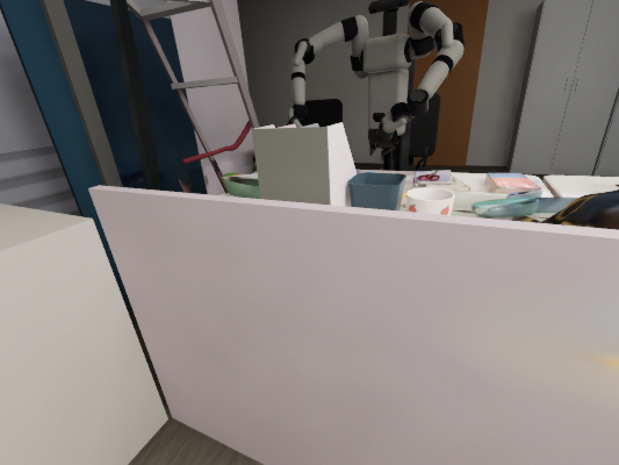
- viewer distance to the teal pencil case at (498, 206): 88 centimeters
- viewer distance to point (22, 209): 93 centimeters
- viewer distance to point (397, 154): 159 centimeters
